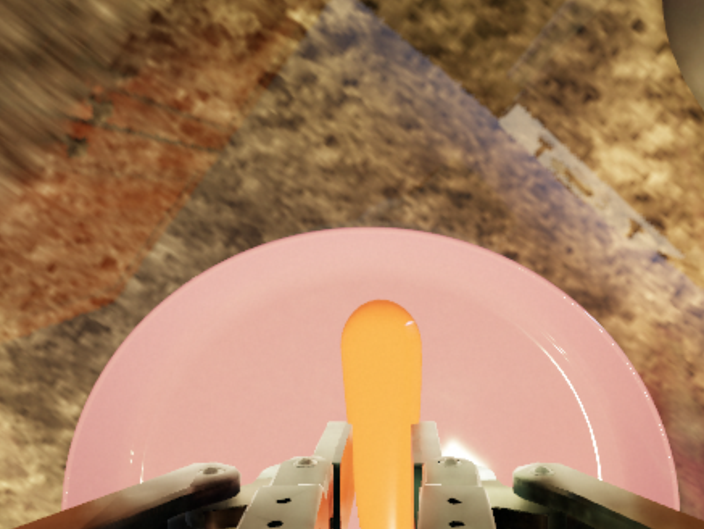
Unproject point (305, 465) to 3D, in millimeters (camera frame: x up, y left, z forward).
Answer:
(-42, 9, 130)

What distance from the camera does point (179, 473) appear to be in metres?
0.127

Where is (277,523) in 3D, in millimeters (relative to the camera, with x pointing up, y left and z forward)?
(-39, 11, 93)

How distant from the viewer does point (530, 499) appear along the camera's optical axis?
0.382 feet

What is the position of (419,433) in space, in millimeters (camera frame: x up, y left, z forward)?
(-45, -18, 160)

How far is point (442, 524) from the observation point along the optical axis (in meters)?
0.090

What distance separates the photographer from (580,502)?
0.107m

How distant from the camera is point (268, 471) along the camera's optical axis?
14.3 centimetres

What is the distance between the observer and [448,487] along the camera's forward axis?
10.4 cm

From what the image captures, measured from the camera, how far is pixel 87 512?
10.9 centimetres

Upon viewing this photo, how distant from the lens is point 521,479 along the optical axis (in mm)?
118

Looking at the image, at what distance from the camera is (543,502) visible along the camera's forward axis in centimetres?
11.4
